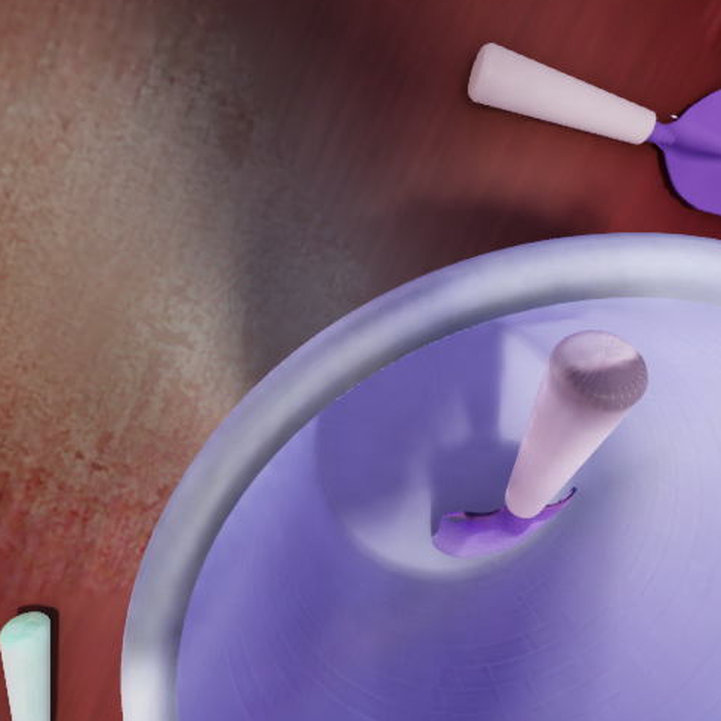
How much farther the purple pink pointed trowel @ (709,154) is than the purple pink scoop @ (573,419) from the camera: 13.2 cm.
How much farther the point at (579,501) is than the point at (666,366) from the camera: 9.8 cm.
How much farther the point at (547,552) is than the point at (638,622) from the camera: 7.2 cm.
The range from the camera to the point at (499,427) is 27.2 cm.
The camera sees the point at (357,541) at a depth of 28.1 cm.
